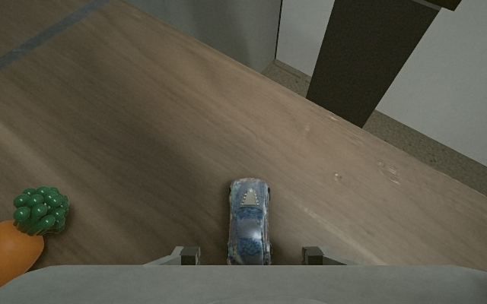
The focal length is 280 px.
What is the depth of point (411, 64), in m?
1.101
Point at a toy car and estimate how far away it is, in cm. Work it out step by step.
Location: (255, 200)
Endpoints: (229, 221), (267, 221)
Apparent size = 267 - 229 = 38 px
True size ≈ 2.9 cm
Depth = focal length · true size / apparent size = 280 · 2.9 / 38 = 21.4 cm
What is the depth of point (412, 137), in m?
1.294
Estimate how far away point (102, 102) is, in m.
0.285
